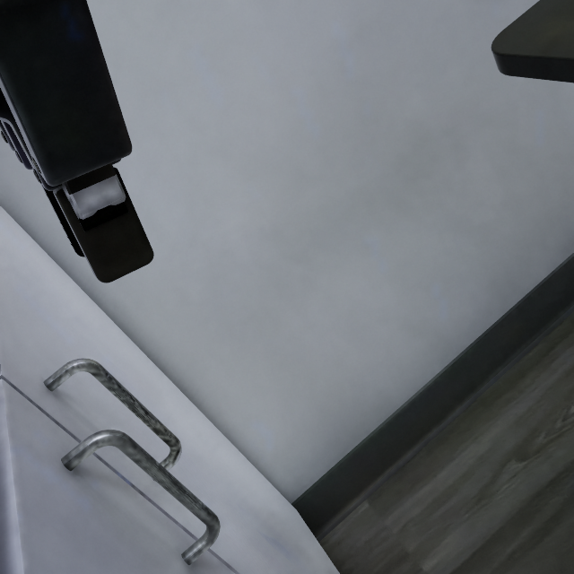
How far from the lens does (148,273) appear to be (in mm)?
833

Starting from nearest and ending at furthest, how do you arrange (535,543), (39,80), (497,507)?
(39,80) → (535,543) → (497,507)

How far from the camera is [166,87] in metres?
0.759

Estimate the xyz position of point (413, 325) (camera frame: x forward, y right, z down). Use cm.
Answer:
(106.6, 21.0, 6.4)

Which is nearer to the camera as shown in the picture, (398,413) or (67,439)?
(67,439)

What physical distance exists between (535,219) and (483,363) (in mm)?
275

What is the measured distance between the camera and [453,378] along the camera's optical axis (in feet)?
3.763

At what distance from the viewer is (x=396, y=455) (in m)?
1.155

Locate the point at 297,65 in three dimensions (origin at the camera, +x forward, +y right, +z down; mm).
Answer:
(819, 13, -285)

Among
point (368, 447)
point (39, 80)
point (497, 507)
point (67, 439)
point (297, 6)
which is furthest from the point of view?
point (368, 447)

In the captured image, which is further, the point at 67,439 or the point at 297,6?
the point at 297,6

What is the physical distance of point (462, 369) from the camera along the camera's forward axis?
114.9cm

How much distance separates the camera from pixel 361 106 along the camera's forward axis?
34.64 inches

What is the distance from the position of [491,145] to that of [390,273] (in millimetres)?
255

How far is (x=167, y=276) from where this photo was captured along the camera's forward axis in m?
0.846

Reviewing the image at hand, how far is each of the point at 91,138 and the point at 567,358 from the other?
112.6 centimetres

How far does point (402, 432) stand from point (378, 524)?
16.1 centimetres

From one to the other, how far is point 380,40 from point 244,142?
0.764 feet

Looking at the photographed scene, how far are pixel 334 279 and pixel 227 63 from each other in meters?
0.351

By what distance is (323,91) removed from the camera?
2.781 feet

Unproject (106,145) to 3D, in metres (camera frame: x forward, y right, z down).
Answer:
(0.187, -0.053, -0.041)

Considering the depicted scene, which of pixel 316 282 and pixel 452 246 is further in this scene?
pixel 452 246

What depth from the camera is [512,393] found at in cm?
115.1
